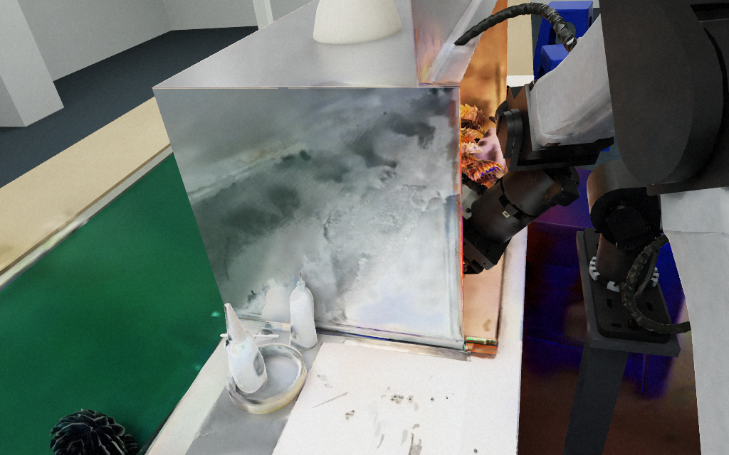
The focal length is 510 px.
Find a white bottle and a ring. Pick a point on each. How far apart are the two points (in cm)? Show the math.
White bottle: pixel (253, 379), depth ≈ 53.5 cm
Ring: pixel (246, 402), depth ≈ 51.8 cm
Gap in the image plane ≈ 1.9 cm
Depth gap = 53.5 - 51.8 = 1.7 cm
Total distance = sqrt(gap in the image plane^2 + depth gap^2) = sqrt(1.9^2 + 1.7^2) = 2.5 cm
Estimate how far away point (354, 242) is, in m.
0.52
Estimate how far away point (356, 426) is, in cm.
49.7
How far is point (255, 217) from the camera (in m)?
0.54
